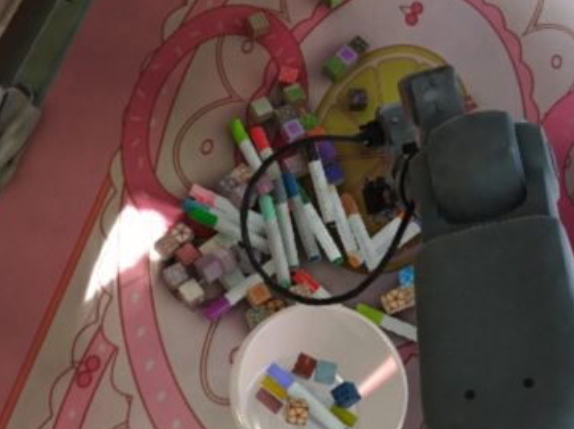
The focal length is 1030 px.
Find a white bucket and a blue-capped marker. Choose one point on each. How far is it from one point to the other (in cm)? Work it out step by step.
White bucket: pixel (293, 331), depth: about 102.3 cm
Blue-capped marker: pixel (314, 248), depth: about 112.0 cm
Gap in the image plane: about 8.3 cm
Depth gap = 112.0 - 102.3 = 9.7 cm
Straight-line distance = sqrt(gap in the image plane^2 + depth gap^2) = sqrt(8.3^2 + 9.7^2) = 12.8 cm
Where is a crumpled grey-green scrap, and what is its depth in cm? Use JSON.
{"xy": [24, 116], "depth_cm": 113.4}
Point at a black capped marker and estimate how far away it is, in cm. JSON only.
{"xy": [315, 164], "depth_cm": 114.0}
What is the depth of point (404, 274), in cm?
111.5
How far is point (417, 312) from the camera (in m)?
0.626
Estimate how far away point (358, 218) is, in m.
1.133
